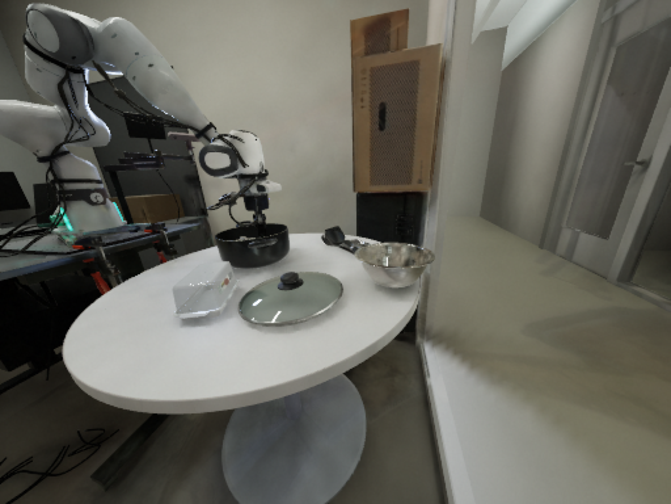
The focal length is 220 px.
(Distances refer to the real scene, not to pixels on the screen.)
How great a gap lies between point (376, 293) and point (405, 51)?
955 mm

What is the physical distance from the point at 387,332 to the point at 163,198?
2.413m

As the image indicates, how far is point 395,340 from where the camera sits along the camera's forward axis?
138.6cm

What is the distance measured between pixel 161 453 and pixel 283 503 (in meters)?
0.546

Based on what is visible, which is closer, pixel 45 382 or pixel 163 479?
pixel 163 479

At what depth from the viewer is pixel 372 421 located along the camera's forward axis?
0.936 metres

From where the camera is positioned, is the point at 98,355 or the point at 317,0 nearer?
the point at 98,355

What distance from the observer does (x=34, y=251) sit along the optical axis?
0.670 meters

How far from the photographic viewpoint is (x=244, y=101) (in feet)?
5.831

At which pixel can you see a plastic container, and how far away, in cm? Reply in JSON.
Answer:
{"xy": [190, 292], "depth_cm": 44.7}

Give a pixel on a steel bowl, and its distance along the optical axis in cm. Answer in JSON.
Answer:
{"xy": [382, 259], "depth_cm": 65.6}

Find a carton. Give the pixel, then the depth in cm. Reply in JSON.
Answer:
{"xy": [402, 84], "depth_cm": 89.3}

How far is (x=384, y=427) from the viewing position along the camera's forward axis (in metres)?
0.914

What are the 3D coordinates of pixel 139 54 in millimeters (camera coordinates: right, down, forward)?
(-473, -476, 529)

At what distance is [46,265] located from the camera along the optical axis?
1.879ft

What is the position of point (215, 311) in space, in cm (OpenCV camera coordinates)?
(-25.2, 12.5, 46.1)

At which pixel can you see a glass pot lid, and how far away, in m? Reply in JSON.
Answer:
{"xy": [271, 306], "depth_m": 0.453}

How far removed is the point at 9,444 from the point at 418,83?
2.273 meters

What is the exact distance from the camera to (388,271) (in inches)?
19.75

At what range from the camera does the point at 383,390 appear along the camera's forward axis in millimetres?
1070

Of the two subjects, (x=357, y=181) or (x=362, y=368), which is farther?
(x=362, y=368)
